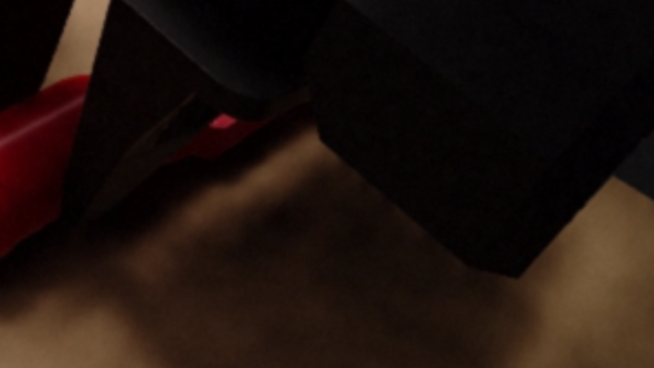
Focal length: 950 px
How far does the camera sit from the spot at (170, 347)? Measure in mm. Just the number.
195
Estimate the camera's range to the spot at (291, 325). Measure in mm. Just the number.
207
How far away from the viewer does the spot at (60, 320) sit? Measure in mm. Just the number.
192
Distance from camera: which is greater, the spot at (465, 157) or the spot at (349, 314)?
spot at (349, 314)
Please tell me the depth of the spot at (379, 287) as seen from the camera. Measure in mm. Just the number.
221
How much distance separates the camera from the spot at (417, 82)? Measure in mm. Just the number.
119
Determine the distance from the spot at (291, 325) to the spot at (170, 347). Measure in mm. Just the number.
27
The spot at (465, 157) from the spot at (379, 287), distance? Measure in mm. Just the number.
106
